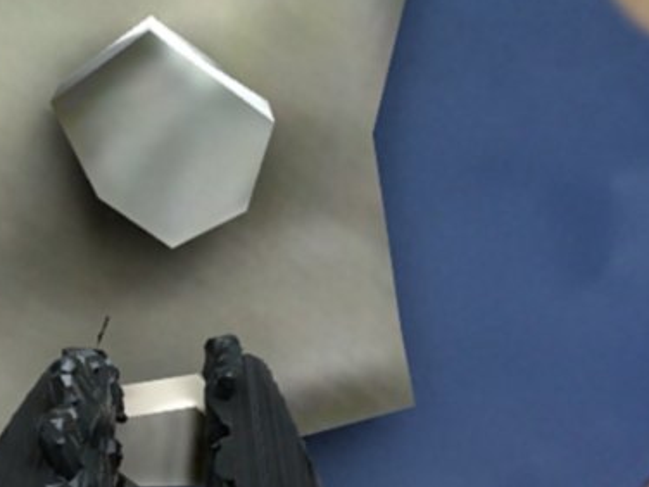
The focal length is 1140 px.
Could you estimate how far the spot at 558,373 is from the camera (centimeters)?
The camera is 12.5 centimeters from the spot at 558,373.
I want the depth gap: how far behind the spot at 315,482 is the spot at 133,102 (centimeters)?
by 2.0 centimeters
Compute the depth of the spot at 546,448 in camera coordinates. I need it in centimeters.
Roughly 12.8 centimeters.
